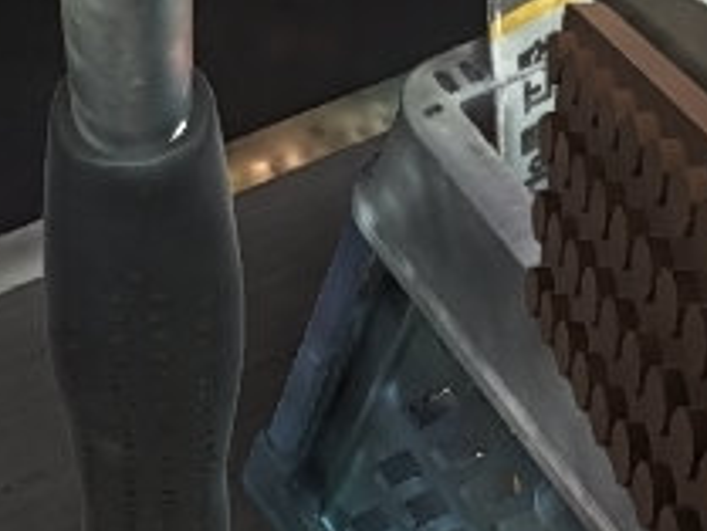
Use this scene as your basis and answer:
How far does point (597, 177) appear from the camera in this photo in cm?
9.0

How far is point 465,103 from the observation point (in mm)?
286

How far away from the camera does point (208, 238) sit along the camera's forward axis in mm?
164

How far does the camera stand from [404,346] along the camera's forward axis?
0.325 m

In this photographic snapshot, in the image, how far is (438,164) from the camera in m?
0.277

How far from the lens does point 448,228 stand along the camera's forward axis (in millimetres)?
284

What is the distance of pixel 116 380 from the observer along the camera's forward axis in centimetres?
18.5
